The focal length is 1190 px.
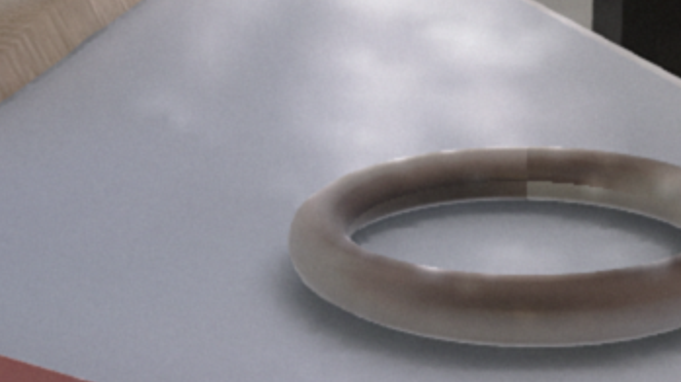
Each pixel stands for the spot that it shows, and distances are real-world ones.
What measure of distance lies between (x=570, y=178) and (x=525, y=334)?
6.0 cm

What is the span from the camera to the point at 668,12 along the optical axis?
577 millimetres

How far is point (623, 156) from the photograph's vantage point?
0.213 metres

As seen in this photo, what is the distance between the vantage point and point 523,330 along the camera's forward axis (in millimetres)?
160

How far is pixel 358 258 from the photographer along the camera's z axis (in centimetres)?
17.3

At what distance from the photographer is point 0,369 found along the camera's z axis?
0.437 ft

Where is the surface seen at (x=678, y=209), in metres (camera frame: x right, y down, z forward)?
(0.055, 0.003, 0.199)

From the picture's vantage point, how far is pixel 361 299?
0.170 meters

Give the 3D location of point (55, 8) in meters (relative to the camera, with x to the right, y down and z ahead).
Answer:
(-0.091, -0.059, 0.377)

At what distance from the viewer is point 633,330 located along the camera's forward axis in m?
0.162

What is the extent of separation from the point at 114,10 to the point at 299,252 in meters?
0.271

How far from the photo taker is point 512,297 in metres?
0.161

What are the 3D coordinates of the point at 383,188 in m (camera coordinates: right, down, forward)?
(0.007, -0.001, 0.210)

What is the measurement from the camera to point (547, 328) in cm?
16.0

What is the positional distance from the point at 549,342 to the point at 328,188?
0.056 m
